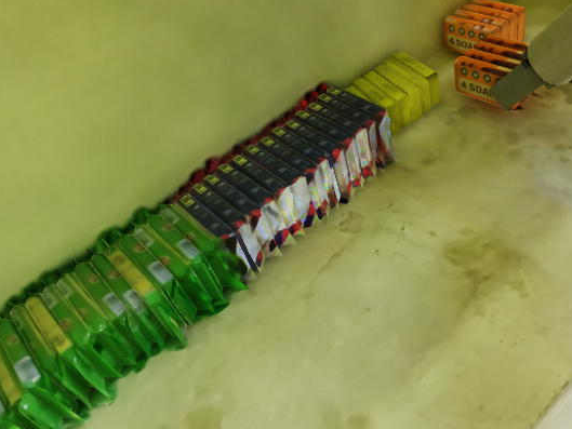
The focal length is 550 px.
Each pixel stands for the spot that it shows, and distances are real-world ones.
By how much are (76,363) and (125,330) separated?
4.2 cm

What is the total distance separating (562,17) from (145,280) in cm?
37.1

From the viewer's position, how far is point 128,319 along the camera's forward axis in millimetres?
433

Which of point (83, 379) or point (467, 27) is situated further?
point (467, 27)

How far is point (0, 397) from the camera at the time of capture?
0.40 metres

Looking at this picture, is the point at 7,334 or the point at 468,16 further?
the point at 468,16

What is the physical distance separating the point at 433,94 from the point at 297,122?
0.16 meters

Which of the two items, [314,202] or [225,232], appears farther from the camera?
[314,202]

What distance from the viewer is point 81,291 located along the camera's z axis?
0.46 m

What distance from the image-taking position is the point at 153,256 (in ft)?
1.52

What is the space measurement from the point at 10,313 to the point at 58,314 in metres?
0.05

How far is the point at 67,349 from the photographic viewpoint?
417mm

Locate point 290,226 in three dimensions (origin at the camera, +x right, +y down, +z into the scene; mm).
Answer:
(5, 11, 498)

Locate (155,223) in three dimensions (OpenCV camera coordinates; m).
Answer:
(-0.113, 0.008, 0.493)

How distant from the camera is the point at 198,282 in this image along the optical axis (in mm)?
458

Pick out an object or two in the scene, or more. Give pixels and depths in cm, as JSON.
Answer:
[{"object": "green packet", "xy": [198, 233], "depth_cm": 46.8}, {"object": "yellow soap box", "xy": [421, 70], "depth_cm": 57.8}, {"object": "dark soap pack", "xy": [222, 171], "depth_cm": 51.3}]

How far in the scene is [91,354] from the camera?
426mm

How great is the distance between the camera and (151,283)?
1.446ft
